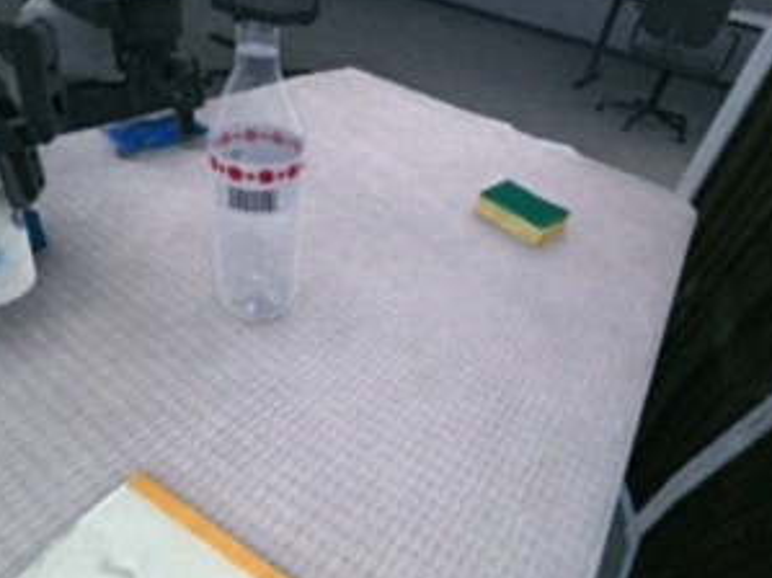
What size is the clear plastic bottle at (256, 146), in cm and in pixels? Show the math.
True size ≈ 21.7 cm
Edges: (256, 23), (256, 319)
Size in the image = 319 - 23 = 296 px
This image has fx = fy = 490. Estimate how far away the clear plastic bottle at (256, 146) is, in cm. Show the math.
Depth = focal length × true size / size in the image = 490 × 21.7 / 296 = 35.9 cm
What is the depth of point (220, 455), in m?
0.316
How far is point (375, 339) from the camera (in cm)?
41.9
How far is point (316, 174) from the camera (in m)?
0.632
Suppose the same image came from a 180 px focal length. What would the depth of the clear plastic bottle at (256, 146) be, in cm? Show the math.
Depth = focal length × true size / size in the image = 180 × 21.7 / 296 = 13.2 cm
